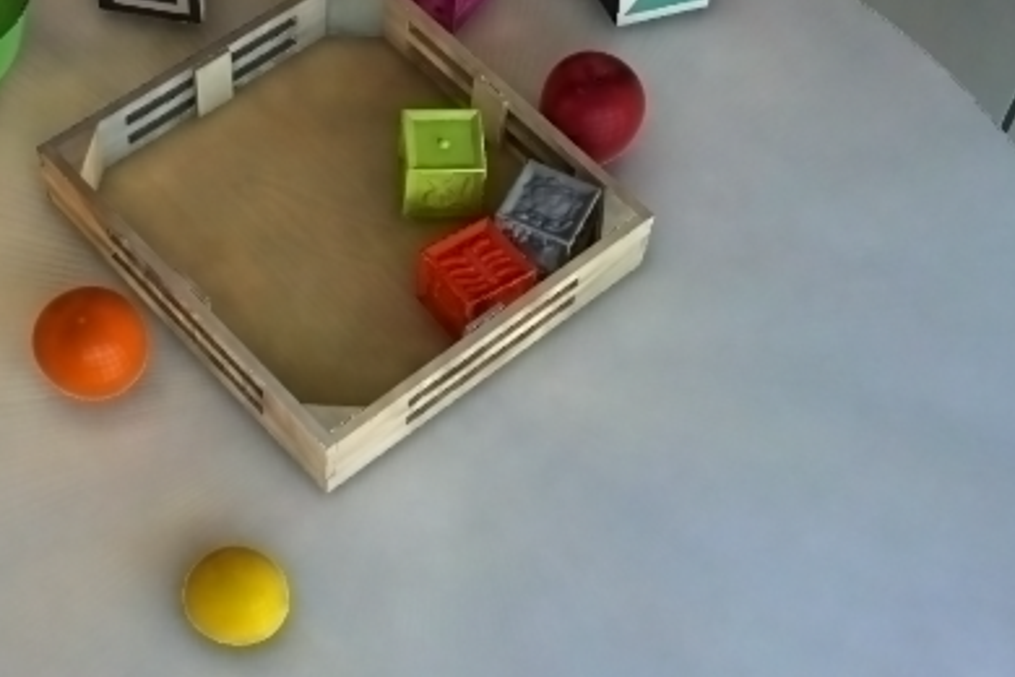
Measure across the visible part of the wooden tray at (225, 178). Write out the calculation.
Physical size ≈ 30.6 cm
Edges: (201, 49), (501, 367)
Apparent size = √((501 − 201)² + (367 − 49)²) = 437 px
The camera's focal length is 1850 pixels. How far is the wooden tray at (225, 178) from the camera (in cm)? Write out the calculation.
Depth = focal length × physical size ÷ apparent size = 1850 × 30.6 ÷ 437 = 129.5 cm
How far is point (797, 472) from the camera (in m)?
1.185
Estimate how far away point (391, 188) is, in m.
1.282
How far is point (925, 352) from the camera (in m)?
1.241
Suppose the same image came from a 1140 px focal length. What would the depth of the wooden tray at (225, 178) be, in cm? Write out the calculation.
Depth = focal length × physical size ÷ apparent size = 1140 × 30.6 ÷ 437 = 79.8 cm
